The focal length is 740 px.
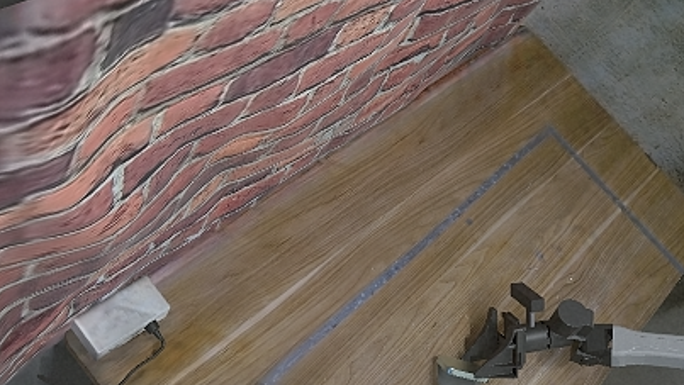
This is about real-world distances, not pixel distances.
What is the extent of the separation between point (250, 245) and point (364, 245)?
0.791 ft

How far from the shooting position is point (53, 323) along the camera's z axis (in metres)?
1.068

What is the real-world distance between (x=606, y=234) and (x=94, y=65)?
1518 millimetres

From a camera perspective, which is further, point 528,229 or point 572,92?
point 572,92

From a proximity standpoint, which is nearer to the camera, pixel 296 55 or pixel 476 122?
pixel 296 55

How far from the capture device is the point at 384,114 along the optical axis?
161.9 cm

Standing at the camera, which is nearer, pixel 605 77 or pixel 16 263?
pixel 16 263

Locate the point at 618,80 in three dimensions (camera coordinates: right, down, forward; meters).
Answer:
(0.726, -0.294, 1.959)

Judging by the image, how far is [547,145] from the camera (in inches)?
73.27

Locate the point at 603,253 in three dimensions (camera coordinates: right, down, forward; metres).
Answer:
(0.619, 0.145, 1.759)

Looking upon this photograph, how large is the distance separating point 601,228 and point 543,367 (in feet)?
1.428

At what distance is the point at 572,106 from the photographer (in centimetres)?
197.3

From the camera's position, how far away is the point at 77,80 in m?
0.520

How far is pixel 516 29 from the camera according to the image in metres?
2.016

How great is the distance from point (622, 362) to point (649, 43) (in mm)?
863

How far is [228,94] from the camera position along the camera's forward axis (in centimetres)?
84.7

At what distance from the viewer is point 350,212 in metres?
1.525

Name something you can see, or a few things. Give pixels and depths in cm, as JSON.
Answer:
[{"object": "white power strip", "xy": [133, 306], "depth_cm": 120.6}]
